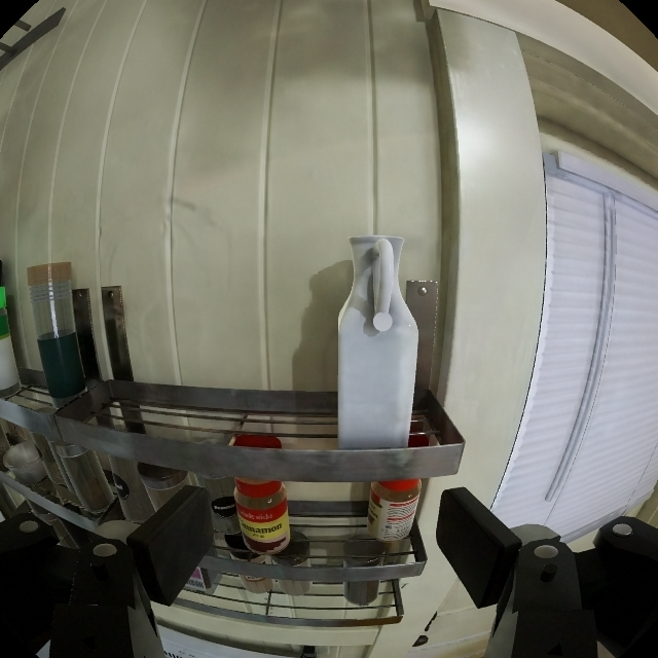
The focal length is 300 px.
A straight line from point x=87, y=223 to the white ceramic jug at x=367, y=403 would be 29.9 centimetres long.
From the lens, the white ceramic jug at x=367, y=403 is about 17.3 centimetres away.
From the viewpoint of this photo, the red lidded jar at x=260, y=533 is 20.8 centimetres away.
